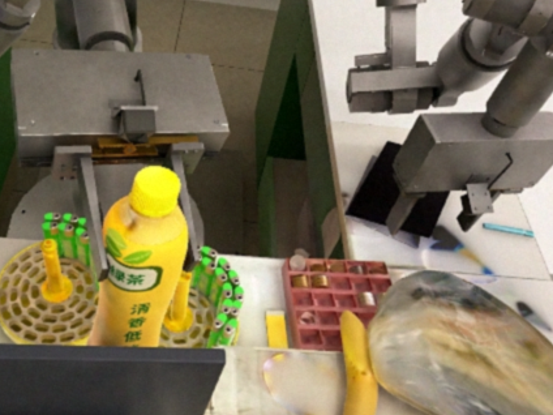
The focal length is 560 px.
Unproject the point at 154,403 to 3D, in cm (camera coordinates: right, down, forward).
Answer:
(-7.7, 12.3, 35.0)

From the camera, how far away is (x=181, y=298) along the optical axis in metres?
0.66

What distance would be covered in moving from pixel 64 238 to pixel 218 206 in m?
1.18

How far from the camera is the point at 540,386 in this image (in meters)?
0.70

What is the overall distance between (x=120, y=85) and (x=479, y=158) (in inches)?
16.07

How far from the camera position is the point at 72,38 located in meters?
0.89

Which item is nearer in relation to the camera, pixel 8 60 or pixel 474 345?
pixel 474 345

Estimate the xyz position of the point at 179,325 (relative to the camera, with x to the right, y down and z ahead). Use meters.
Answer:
(-0.123, 0.148, 0.702)

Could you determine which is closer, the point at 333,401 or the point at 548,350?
the point at 333,401

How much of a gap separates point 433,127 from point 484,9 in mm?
133

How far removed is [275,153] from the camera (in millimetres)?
1823

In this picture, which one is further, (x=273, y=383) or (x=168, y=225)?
(x=273, y=383)

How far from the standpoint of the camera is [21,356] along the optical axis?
284 mm

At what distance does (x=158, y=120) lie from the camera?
1.408ft

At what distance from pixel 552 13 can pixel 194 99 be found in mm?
315

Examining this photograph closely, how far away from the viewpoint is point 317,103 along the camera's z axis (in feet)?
3.99

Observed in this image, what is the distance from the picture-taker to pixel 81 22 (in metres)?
0.46

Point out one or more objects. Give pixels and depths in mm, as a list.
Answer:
- yellow drink bottle (127, 306): 392 mm
- banana (355, 333): 681 mm
